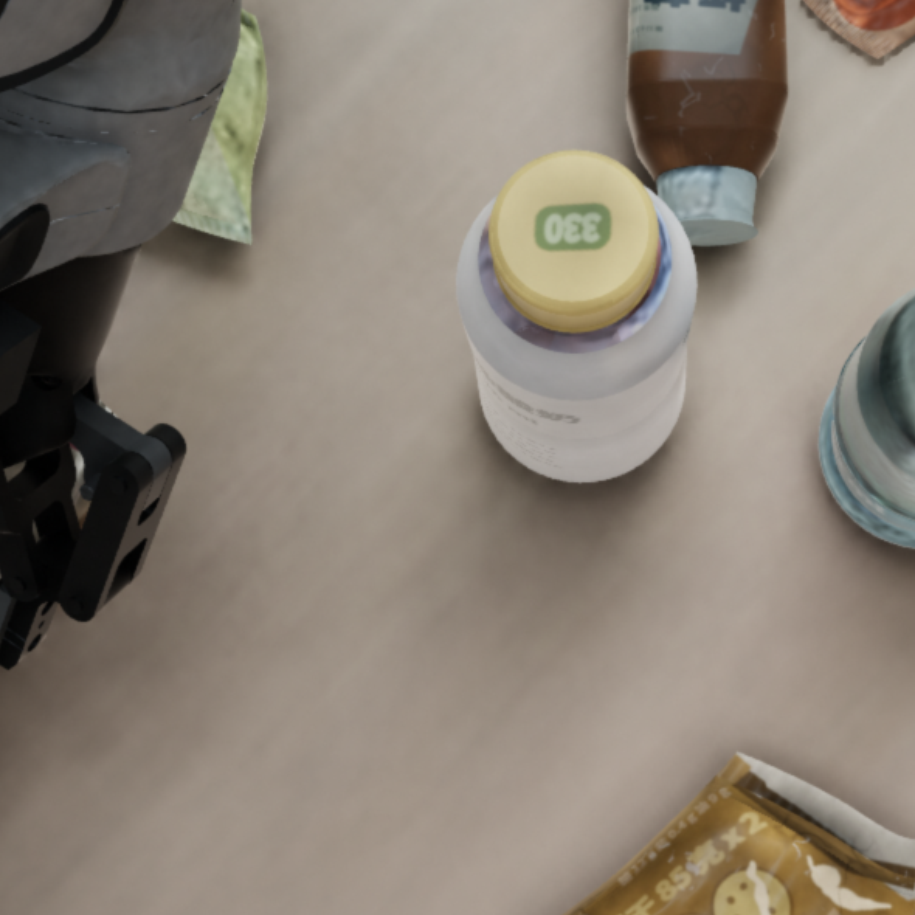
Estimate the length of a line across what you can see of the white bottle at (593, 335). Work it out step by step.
Real size ≈ 5.9 cm
Opposite edges: (470, 343), (690, 329)
Apparent size = √((690 − 470)² + (343 − 329)²) = 220 px
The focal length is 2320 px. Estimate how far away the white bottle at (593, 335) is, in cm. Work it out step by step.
Distance from the camera = focal length × real size ÷ apparent size = 2320 × 5.9 ÷ 220 = 62.2 cm
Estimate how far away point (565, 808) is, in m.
0.744
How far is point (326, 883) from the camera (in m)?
0.744
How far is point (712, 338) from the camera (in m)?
0.771
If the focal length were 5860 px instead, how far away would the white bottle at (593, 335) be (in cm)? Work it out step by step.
Distance from the camera = focal length × real size ÷ apparent size = 5860 × 5.9 ÷ 220 = 157.2 cm
